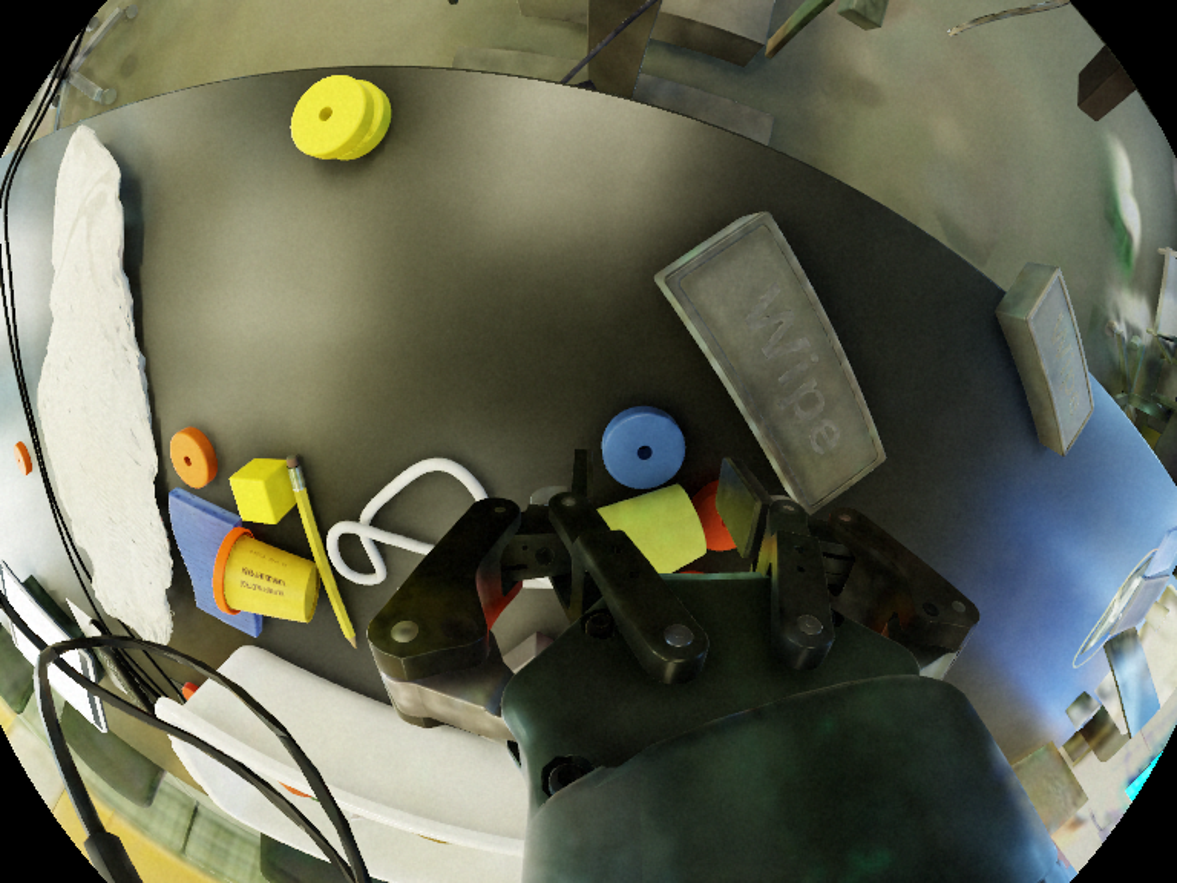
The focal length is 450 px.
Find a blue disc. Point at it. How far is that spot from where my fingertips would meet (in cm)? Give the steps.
Where the fingertips would meet: at (654, 472), depth ≈ 17.2 cm
Blue disc: at (638, 463), depth ≈ 19.4 cm
Forward = object depth - fingertip depth = 19.4 - 17.2 = 2.2 cm
Right of the fingertips ≈ -0.4 cm
Down from the fingertips ≈ -0.2 cm
Total distance = sqrt(forward^2 + right^2 + down^2) = sqrt(2.2^2 + (-0.4)^2 + (-0.2)^2) = 2.2 cm
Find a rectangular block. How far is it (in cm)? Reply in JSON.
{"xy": [1041, 353], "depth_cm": 15.7}
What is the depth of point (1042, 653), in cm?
32.9
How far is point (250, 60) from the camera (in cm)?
59.1
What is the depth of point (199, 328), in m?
0.174
